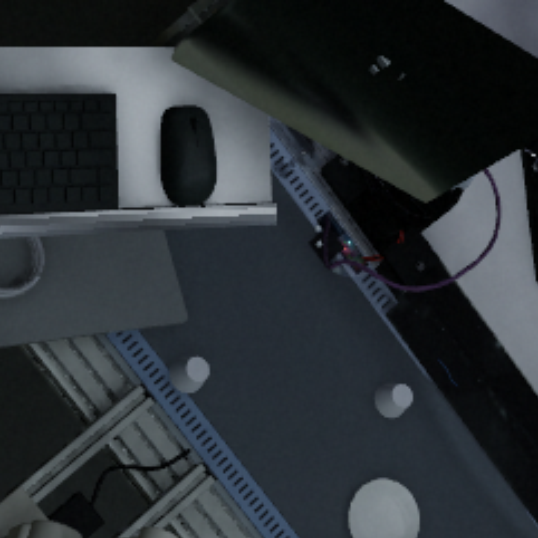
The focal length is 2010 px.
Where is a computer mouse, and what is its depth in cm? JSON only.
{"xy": [197, 157], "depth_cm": 217.2}
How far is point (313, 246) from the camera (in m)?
2.69
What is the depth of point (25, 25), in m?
3.37
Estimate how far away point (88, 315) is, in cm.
248.2
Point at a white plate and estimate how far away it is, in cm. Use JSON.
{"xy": [396, 519], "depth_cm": 267.0}
